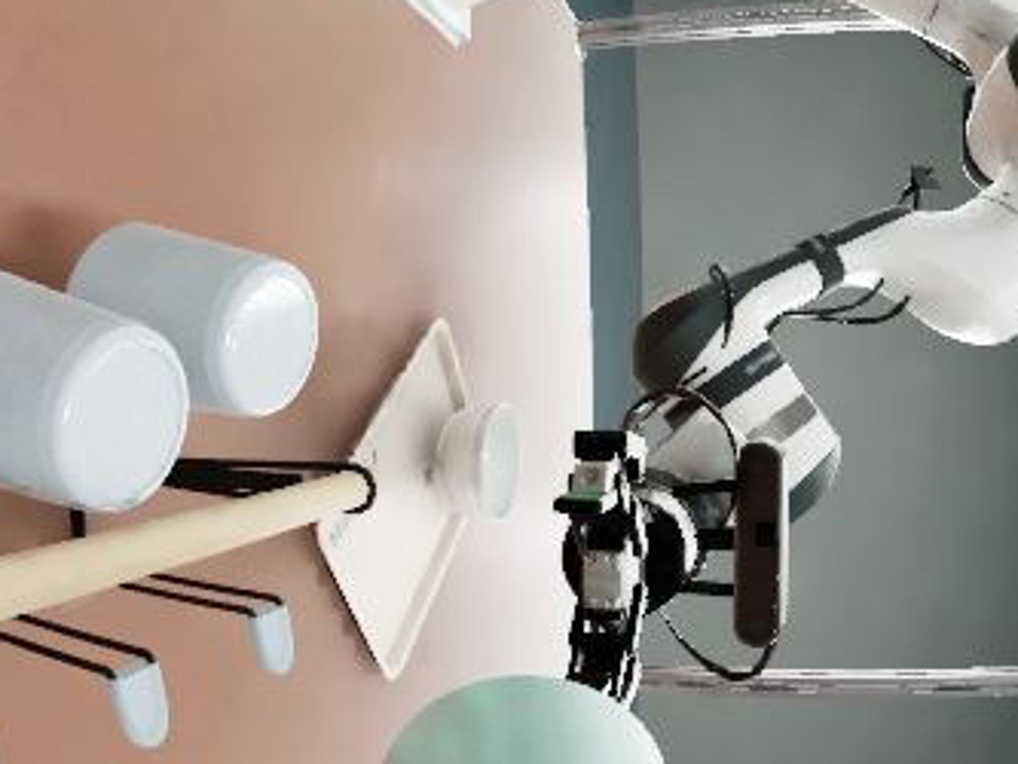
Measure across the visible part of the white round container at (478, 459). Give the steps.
Physical size ≈ 11.4 cm
Endpoints: (478, 404), (478, 521)
Size in the image = 521 − 404 = 117 px
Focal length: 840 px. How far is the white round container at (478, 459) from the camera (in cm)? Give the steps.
Distance from the camera = focal length × physical size / size in the image = 840 × 11.4 / 117 = 81.8 cm
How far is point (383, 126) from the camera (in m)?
0.741
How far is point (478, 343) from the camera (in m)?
0.955
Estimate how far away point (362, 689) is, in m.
0.672
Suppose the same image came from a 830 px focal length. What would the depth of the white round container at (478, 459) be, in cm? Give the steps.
Distance from the camera = focal length × physical size / size in the image = 830 × 11.4 / 117 = 80.9 cm
